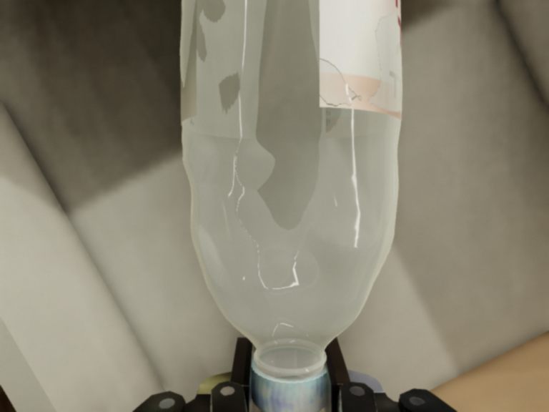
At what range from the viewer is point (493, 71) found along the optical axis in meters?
0.18

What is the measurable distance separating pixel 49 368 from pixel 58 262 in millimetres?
49

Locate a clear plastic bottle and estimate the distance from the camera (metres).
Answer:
[297, 132], 0.108 metres

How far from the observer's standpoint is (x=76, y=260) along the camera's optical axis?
180 mm

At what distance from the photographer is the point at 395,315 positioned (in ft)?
0.63

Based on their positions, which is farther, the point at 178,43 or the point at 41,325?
the point at 178,43

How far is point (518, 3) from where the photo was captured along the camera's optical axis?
0.17 metres

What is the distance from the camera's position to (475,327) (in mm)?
192

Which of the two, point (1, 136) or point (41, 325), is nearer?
point (41, 325)

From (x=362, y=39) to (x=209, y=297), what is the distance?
139 millimetres

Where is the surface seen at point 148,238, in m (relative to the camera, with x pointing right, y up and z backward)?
(-0.064, -0.016, -0.191)

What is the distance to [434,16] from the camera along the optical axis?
0.18 meters

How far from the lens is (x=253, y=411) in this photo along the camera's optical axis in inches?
7.73

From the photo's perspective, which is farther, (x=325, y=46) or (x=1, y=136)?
(x=1, y=136)

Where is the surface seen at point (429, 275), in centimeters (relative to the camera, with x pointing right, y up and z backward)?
(7.8, -3.5, -19.1)

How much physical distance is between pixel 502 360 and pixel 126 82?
0.763ft

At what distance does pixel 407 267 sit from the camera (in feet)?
0.63

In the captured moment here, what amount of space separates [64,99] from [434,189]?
190 millimetres
